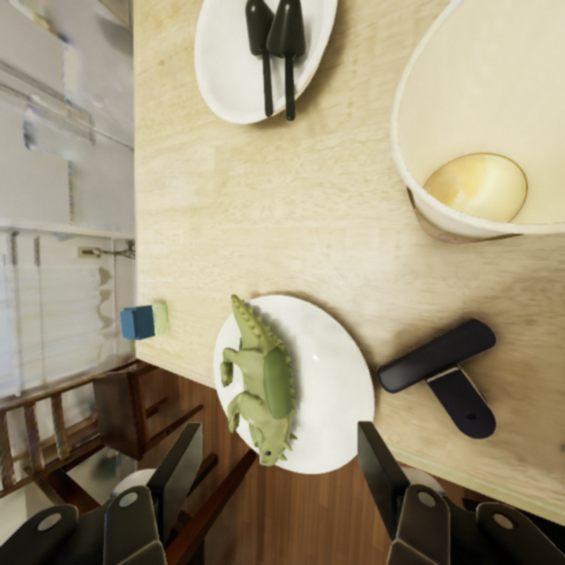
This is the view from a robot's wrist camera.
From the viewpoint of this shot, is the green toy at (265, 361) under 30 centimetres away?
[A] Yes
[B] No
[A]
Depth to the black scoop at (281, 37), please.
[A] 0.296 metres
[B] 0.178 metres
[B]
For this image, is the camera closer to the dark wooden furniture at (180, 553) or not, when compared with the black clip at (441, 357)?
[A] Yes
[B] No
[B]
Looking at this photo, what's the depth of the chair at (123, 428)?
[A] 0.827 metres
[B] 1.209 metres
[B]
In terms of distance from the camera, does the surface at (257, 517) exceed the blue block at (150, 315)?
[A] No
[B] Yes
[B]
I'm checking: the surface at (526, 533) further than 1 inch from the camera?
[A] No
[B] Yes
[B]
